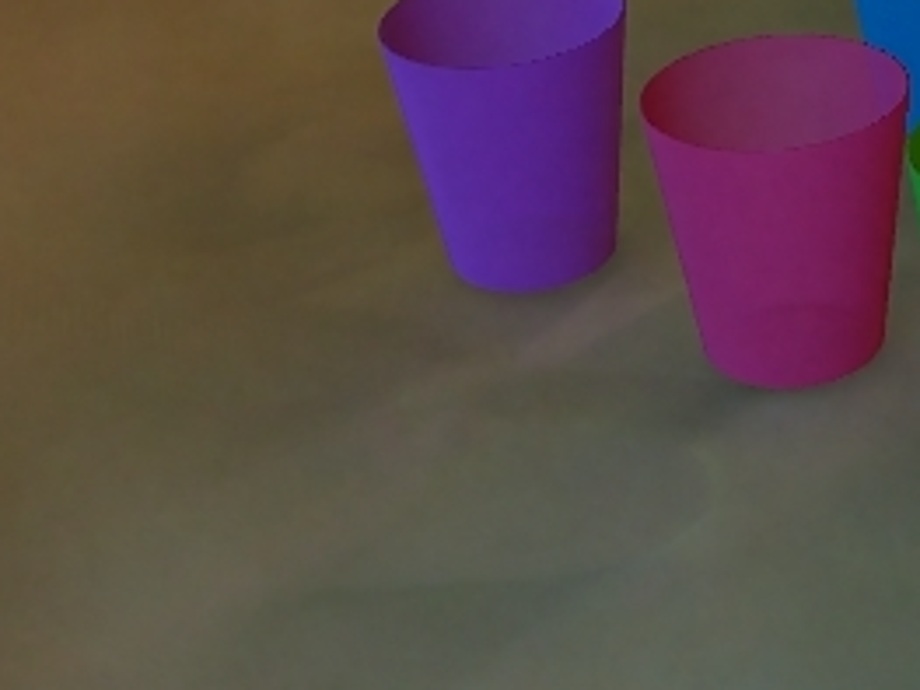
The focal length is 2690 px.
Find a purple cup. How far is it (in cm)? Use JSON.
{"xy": [547, 204], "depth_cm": 82.0}
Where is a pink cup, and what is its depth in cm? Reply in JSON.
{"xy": [785, 281], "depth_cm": 75.1}
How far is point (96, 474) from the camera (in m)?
0.78
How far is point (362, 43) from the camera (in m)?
1.02
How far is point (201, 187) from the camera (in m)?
0.93
